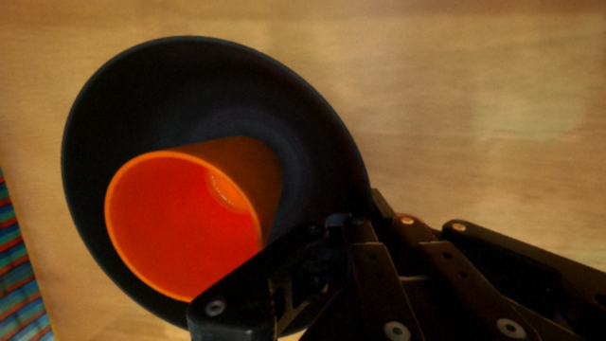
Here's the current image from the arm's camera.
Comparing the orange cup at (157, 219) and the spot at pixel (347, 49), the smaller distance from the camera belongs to the orange cup at (157, 219).
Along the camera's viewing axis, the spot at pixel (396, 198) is 23.4 cm out.
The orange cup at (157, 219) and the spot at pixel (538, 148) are 24.8 cm apart.
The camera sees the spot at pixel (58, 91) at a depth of 25.8 cm.
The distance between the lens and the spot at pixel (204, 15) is 21.8 cm.
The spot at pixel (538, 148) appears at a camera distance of 20.6 cm.
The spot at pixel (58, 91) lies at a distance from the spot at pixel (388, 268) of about 30.5 cm.
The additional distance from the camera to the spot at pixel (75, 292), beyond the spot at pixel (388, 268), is 24.2 cm.
